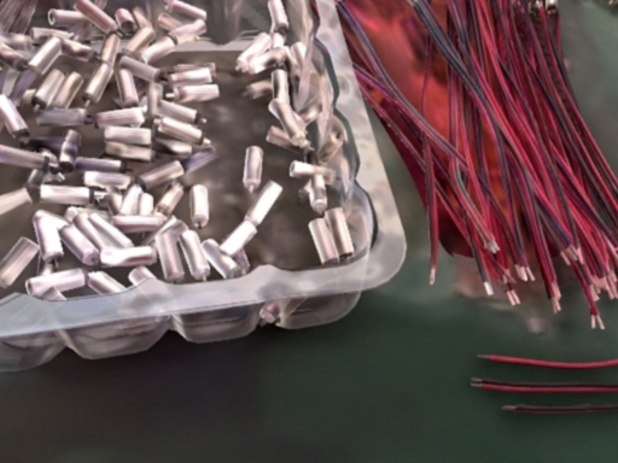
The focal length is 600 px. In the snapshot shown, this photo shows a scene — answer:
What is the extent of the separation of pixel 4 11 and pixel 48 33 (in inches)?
0.77

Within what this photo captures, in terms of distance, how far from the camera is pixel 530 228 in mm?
189

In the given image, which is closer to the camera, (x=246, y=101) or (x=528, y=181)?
(x=528, y=181)

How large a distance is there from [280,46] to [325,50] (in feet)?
0.092

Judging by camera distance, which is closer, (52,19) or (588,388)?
(588,388)

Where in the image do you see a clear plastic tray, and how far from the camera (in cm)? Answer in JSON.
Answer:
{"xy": [40, 214], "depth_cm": 18.7}

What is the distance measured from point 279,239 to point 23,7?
4.73 inches

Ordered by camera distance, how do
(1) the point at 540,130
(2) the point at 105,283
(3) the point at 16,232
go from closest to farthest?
1. (2) the point at 105,283
2. (3) the point at 16,232
3. (1) the point at 540,130

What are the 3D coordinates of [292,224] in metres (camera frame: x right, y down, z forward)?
(-0.004, -0.002, 0.196)

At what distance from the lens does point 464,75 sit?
211mm

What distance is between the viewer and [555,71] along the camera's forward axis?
9.44 inches

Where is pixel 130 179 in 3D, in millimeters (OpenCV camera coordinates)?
(-55, -16, 198)

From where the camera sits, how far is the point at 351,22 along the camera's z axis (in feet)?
0.783

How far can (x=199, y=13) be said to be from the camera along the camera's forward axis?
229 mm

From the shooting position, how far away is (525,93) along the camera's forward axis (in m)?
0.222

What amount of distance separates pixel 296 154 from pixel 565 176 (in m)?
0.094

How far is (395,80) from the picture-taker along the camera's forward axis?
0.233m

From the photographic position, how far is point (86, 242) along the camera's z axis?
0.563 feet
